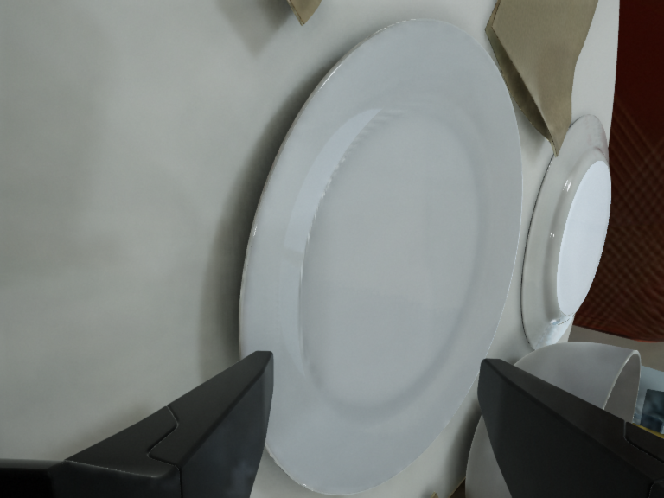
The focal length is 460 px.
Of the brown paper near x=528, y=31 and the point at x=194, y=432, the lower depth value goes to the point at x=194, y=432.
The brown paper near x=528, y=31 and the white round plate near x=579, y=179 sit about 13 cm from each other.
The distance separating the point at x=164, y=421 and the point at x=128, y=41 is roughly 8 cm.
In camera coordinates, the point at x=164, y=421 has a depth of 7 cm.
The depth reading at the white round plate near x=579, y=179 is 32 cm.
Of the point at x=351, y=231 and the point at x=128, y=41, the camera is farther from the point at x=351, y=231.
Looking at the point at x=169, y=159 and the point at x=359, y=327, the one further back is the point at x=359, y=327.
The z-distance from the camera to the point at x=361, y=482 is 19 cm.
